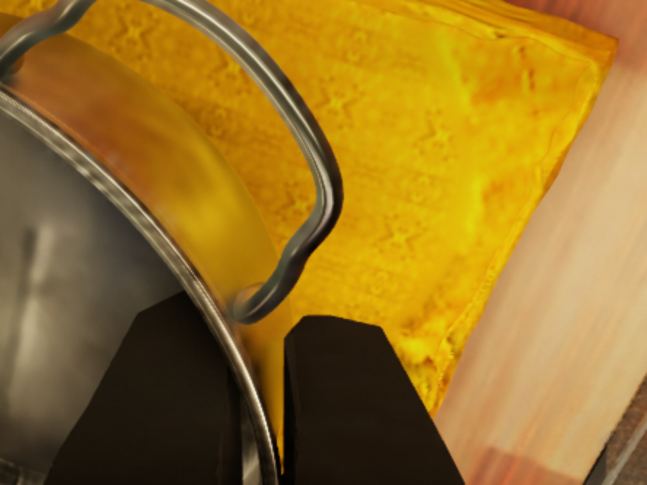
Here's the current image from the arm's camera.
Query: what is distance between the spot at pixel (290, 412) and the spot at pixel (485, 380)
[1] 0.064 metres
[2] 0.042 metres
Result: 1
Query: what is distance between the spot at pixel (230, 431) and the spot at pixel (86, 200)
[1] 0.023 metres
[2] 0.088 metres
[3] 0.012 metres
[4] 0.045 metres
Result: 4
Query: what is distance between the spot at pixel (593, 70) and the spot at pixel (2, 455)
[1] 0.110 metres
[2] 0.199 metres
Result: 1
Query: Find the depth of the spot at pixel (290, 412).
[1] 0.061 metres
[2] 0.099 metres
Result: 2
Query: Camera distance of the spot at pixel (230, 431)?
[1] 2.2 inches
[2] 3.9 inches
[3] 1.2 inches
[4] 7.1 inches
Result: 2
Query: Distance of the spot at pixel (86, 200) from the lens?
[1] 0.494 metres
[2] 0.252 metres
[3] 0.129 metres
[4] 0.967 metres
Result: 3
